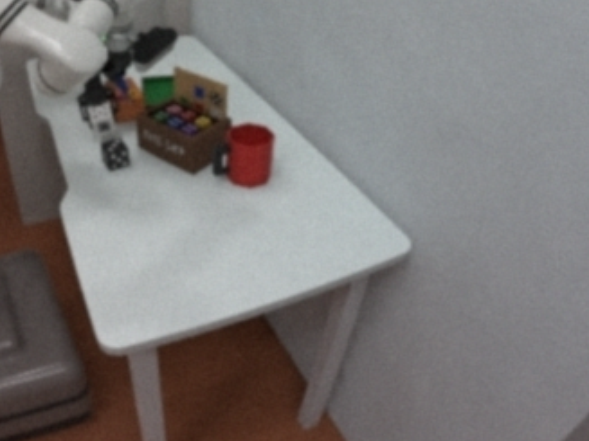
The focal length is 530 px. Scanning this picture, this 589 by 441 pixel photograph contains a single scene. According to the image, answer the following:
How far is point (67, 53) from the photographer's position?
57.3 cm

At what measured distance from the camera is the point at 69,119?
1.190 m

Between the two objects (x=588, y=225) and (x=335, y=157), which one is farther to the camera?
(x=335, y=157)

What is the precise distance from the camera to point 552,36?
0.601 m

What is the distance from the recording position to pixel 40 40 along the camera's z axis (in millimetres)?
566

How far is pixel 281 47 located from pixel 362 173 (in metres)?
0.385

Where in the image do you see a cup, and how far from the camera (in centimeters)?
(245,150), 99.9 centimeters

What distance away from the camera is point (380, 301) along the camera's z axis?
3.698ft

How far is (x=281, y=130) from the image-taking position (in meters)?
1.247

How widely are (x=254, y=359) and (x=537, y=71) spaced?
1.238 meters

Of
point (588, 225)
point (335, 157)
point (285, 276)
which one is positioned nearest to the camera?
point (588, 225)

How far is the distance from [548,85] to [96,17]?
0.630 metres

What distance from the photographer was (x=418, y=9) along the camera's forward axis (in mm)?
793

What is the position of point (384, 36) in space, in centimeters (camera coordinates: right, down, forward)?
(16.8, -31.8, 88.7)

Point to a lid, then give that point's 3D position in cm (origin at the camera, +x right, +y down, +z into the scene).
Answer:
[209,98], at (-17.9, -26.1, 108.5)

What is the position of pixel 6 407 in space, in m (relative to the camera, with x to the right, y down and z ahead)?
(-0.658, 0.483, 1.080)

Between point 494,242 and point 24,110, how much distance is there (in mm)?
1561

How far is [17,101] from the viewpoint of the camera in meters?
1.594

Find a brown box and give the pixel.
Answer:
(200, 157)
